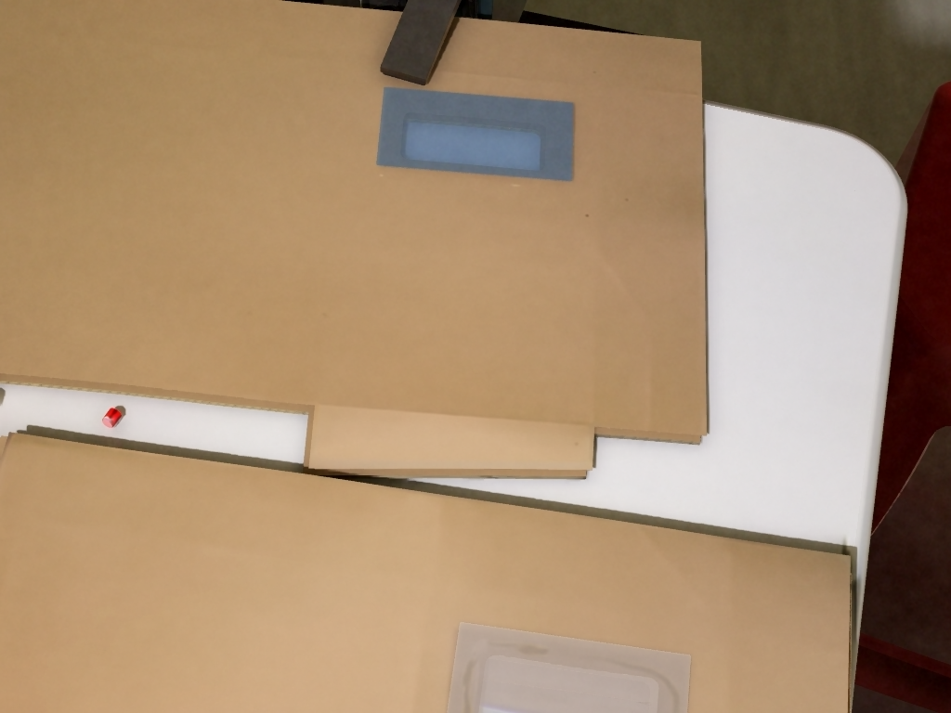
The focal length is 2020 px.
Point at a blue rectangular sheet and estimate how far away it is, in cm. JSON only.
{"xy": [426, 121], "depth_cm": 99.3}
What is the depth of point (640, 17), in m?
2.150
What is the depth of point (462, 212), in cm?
96.3
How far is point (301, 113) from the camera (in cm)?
99.3
